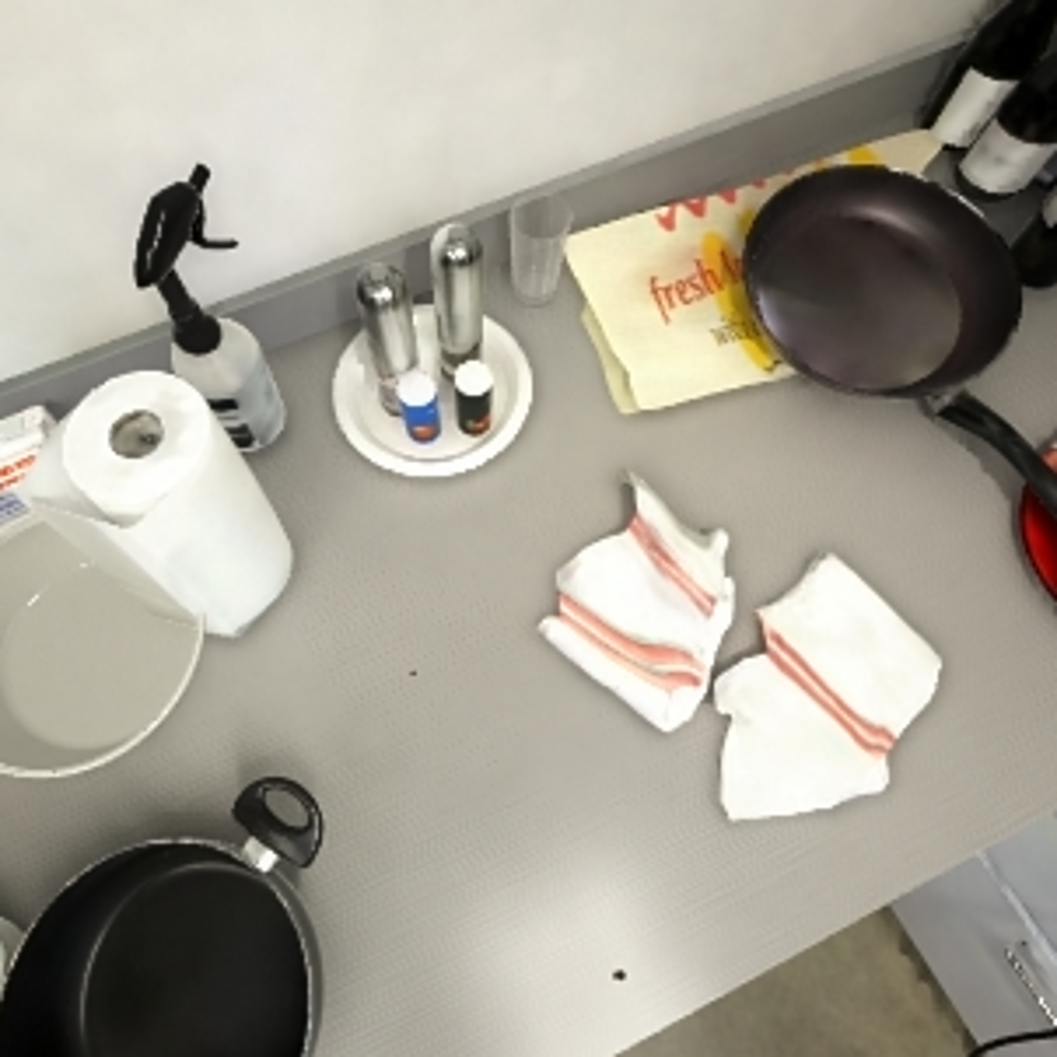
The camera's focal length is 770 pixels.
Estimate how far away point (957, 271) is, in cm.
93.3
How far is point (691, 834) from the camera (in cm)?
71.9
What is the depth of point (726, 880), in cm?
70.4
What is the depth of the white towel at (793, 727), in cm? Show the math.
Real span ≈ 25.9 cm
Opposite edges: (721, 803), (899, 618)
Span in pixels = √((899 − 721)² + (803 − 618)²) = 257 px
Depth = focal length × real span ÷ span in pixels = 770 × 25.9 ÷ 257 = 77.6 cm
